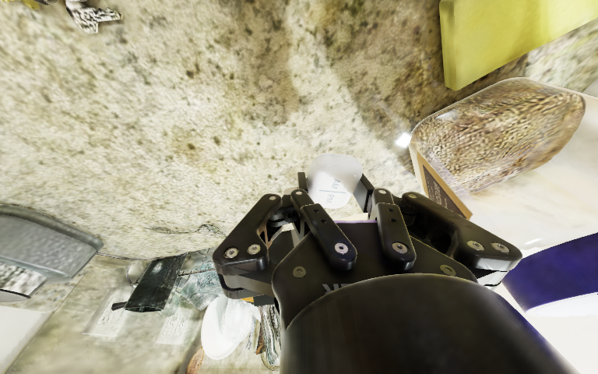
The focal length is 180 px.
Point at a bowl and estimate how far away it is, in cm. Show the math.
Pixel: (240, 315)
Edge pixels: (225, 319), (247, 321)
Size in pixels = √((247 - 225)² + (321 - 319)²) = 22 px
Actual size ≈ 8.3 cm
Distance from the camera = focal length × actual size / size in pixels = 180 × 8.3 / 22 = 67.9 cm
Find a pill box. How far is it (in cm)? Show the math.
Pixel: (337, 190)
Edge pixels: (309, 167), (354, 190)
Size in pixels = √((354 - 309)² + (190 - 167)²) = 51 px
Actual size ≈ 4.5 cm
Distance from the camera = focal length × actual size / size in pixels = 180 × 4.5 / 51 = 15.9 cm
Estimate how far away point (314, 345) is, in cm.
4.1
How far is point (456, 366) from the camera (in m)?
0.029
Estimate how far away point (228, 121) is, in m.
0.203
